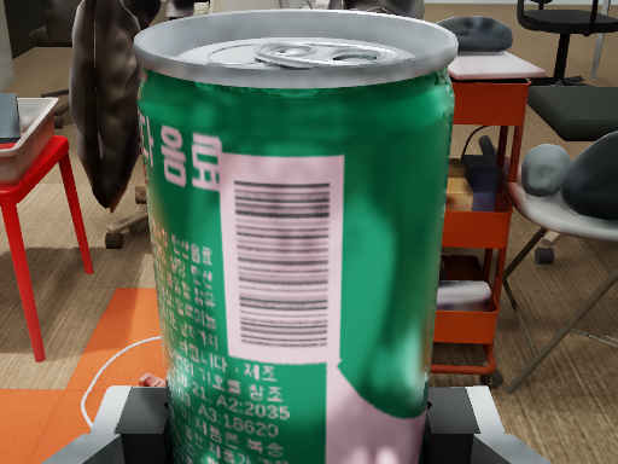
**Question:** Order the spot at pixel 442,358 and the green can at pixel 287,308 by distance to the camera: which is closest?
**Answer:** green can at pixel 287,308

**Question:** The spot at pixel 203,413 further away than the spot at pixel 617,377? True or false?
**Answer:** False.

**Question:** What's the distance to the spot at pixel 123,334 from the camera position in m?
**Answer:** 1.98

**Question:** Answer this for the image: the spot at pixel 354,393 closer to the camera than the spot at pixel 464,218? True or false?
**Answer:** True.

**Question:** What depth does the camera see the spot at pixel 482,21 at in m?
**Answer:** 1.56

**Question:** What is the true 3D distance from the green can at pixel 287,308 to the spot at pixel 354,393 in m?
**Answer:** 0.02

